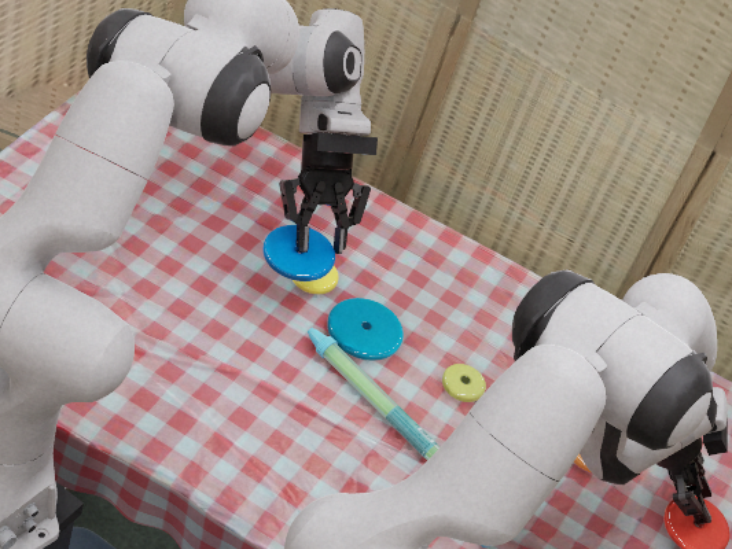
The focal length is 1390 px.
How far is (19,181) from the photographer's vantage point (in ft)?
7.002

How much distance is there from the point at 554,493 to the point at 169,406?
1.829 ft

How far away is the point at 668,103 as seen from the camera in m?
2.313

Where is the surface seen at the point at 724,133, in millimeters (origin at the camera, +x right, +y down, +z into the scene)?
(584, -229, 2276)

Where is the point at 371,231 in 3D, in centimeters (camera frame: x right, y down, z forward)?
(0.9, -7.0, 226.2)

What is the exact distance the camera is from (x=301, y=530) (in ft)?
4.493

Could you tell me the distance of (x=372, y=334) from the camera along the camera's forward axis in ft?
6.840

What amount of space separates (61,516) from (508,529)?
2.135 feet

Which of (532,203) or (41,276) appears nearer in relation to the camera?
(41,276)

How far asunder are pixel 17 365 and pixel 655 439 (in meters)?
0.660

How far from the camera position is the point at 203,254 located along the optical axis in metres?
2.130

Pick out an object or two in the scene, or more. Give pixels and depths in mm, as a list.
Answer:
- blue disc (289, 255): 2029 mm
- yellow green disc (453, 374): 2072 mm
- long green toy (396, 416): 1971 mm
- teal disc (385, 343): 2078 mm

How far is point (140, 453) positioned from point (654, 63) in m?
1.064

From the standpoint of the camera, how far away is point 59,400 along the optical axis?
1487 millimetres

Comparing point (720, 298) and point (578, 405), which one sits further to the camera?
point (720, 298)

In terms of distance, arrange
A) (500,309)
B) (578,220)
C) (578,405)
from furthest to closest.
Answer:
1. (578,220)
2. (500,309)
3. (578,405)

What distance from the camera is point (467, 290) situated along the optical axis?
222.6 centimetres

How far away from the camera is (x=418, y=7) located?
2.505 metres
